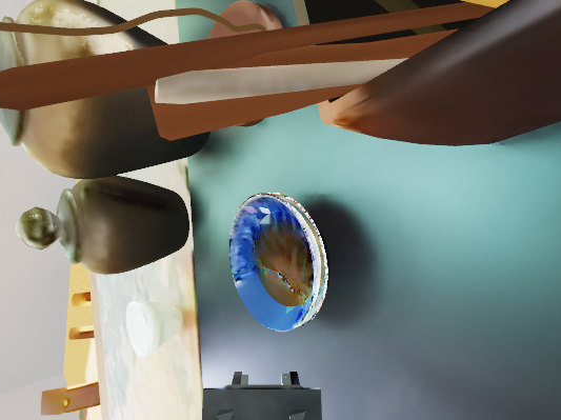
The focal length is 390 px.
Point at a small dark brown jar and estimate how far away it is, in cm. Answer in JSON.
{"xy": [143, 233], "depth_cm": 33.0}
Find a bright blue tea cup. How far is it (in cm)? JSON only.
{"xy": [265, 267], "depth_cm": 26.0}
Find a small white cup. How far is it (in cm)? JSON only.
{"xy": [141, 346], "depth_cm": 39.4}
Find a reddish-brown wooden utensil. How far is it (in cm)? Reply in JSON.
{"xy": [17, 84], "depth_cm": 6.6}
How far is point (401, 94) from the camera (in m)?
0.09
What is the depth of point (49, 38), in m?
0.24
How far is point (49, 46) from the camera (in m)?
0.24
